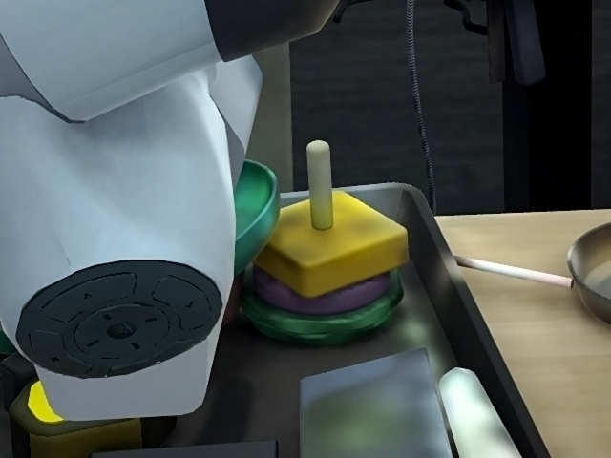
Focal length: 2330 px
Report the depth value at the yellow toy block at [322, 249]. Around 4.0 ft
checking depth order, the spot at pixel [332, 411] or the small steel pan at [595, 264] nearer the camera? The spot at pixel [332, 411]
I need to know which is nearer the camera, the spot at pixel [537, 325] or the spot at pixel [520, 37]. The spot at pixel [537, 325]
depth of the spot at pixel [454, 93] Around 10.6 ft
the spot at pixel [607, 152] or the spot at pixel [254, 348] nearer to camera The spot at pixel [254, 348]
